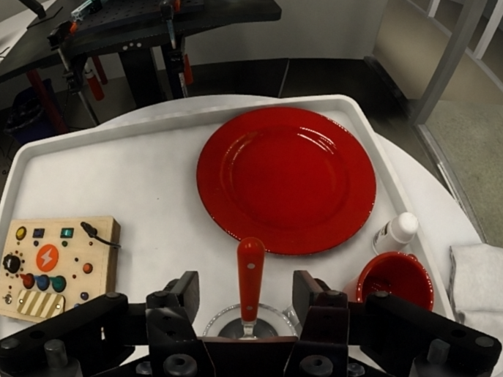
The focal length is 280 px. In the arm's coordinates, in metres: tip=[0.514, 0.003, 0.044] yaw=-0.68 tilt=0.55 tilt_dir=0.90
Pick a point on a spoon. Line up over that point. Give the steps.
Spoon: pixel (252, 260)
Spot straight below the gripper: (245, 301)
Error right in the picture ~ 0.004 m
Error up in the picture ~ 0.020 m
Picture right, in the arm's axes = (cos(yaw), sin(yaw)) = (cos(-0.68), sin(-0.68)) = (0.778, -0.629)
Picture up, in the arm's axes = (-sin(yaw), cos(yaw)) = (0.629, 0.778)
Move = error right * picture right + error up * picture up = 0.004 * (0.778, -0.629) + 0.020 * (0.629, 0.778) = (0.016, 0.013) m
Goal = tip + move = (0.514, 0.003) + (0.016, 0.013) = (0.530, 0.016) m
Length of the move = sqrt(0.016**2 + 0.013**2) = 0.021 m
Already lined up (within 0.02 m)? 0.021 >= 0.02, so no
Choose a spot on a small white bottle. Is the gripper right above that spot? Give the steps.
Small white bottle: pixel (402, 237)
Spot straight below the gripper: (245, 301)
Error right in the picture ~ 0.182 m
Error up in the picture ~ 0.070 m
Picture right, in the arm's axes = (cos(yaw), sin(yaw)) = (cos(-0.68), sin(-0.68)) = (0.778, -0.629)
Picture up, in the arm's axes = (-sin(yaw), cos(yaw)) = (0.629, 0.778)
Move = error right * picture right + error up * picture up = 0.182 * (0.778, -0.629) + 0.070 * (0.629, 0.778) = (0.186, -0.060) m
Goal = tip + move = (0.514, 0.003) + (0.186, -0.060) = (0.700, -0.057) m
Length of the move = sqrt(0.186**2 + (-0.060)**2) = 0.195 m
Lined up (within 0.02 m)? 0.195 >= 0.02, so no
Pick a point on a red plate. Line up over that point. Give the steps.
Red plate: pixel (288, 157)
Spot straight below the gripper: (245, 301)
Error right in the picture ~ 0.065 m
Error up in the picture ~ 0.229 m
Picture right, in the arm's axes = (cos(yaw), sin(yaw)) = (cos(-0.68), sin(-0.68)) = (0.778, -0.629)
Picture up, in the arm's axes = (-sin(yaw), cos(yaw)) = (0.629, 0.778)
Move = error right * picture right + error up * picture up = 0.065 * (0.778, -0.629) + 0.229 * (0.629, 0.778) = (0.195, 0.137) m
Goal = tip + move = (0.514, 0.003) + (0.195, 0.137) = (0.709, 0.140) m
Length of the move = sqrt(0.195**2 + 0.137**2) = 0.238 m
Already lined up (within 0.02 m)? 0.238 >= 0.02, so no
